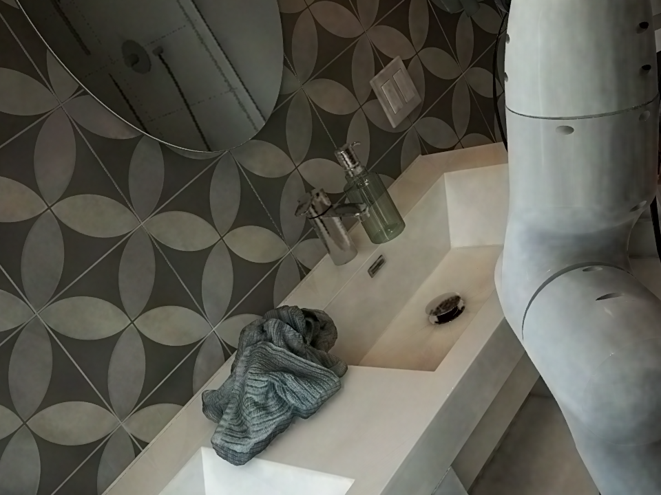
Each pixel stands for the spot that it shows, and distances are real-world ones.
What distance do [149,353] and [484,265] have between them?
2.082 feet

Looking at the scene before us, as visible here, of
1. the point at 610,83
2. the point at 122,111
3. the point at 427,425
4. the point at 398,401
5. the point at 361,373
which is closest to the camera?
the point at 610,83

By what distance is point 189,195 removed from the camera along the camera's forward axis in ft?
4.733

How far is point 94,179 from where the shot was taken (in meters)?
1.324

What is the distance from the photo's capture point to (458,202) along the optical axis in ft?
5.543

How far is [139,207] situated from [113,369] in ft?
0.860

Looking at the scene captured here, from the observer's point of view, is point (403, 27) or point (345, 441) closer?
point (345, 441)

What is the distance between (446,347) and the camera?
1.428 metres

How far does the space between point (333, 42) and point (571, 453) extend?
2.943ft

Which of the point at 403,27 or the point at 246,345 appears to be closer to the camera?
the point at 246,345

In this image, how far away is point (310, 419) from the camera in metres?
1.205

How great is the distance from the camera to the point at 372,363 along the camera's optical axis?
149.5 cm

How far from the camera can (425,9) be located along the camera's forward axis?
1.896 metres

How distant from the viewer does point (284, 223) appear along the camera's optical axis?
1.585m

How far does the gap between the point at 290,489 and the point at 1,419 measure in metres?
0.429

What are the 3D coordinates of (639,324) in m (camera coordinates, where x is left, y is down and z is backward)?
(-0.222, 0.056, -0.620)

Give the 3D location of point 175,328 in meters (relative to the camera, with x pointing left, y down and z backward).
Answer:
(0.257, 0.136, -1.411)
